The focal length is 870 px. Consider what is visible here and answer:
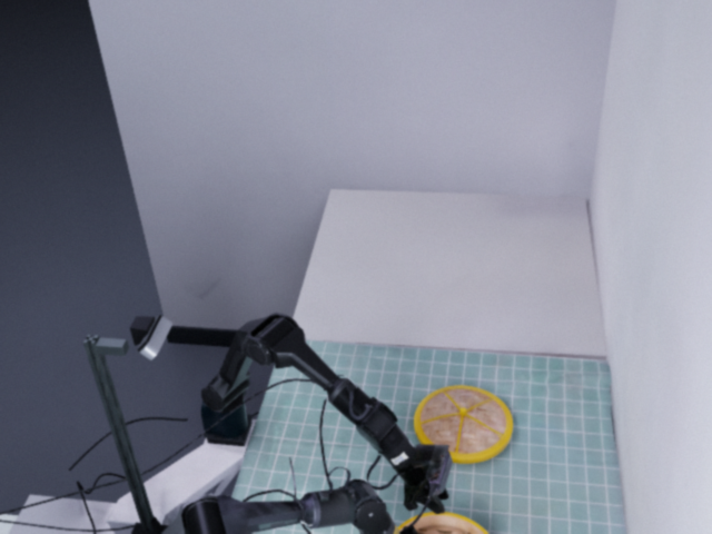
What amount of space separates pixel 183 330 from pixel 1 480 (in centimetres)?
81.6

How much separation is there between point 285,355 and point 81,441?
163.6 centimetres

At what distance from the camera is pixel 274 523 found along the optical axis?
134.0 cm

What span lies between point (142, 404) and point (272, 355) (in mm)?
1628

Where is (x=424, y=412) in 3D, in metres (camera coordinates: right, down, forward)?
(0.155, 0.328, 1.973)

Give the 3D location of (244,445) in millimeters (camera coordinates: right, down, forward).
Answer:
(-250, 399, 1951)

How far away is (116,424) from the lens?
1.544 metres

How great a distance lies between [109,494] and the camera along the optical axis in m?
2.795

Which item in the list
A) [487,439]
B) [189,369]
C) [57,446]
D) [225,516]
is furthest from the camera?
[189,369]

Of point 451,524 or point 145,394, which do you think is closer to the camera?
point 451,524

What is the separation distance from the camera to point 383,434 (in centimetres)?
158.9

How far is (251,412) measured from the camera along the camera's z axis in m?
3.052

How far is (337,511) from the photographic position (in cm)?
137.0

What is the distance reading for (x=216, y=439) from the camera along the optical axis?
1.953 metres

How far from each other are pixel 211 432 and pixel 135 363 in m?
1.426

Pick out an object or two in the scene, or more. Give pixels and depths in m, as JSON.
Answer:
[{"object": "bamboo steamer lid", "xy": [466, 411], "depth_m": 1.942}]

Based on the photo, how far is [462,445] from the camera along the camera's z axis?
1.888 metres

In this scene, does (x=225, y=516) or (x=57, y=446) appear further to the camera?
(x=57, y=446)
